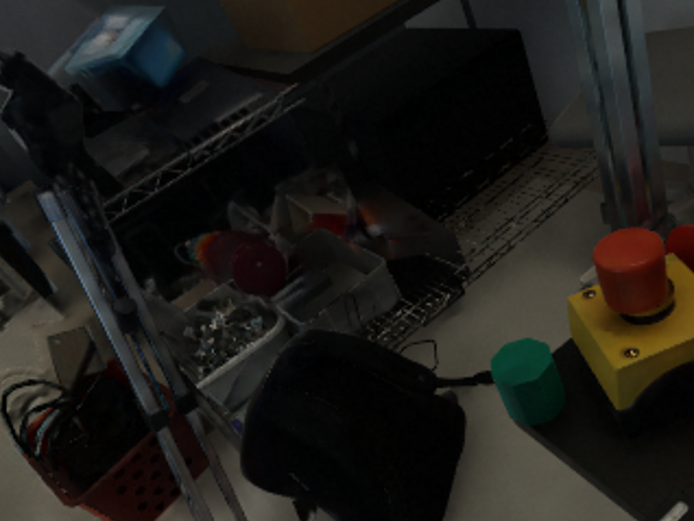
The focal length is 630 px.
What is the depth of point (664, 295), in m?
0.342
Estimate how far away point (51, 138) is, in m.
0.839
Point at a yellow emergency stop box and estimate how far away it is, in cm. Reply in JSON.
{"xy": [686, 336], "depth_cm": 33.5}
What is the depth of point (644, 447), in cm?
36.2
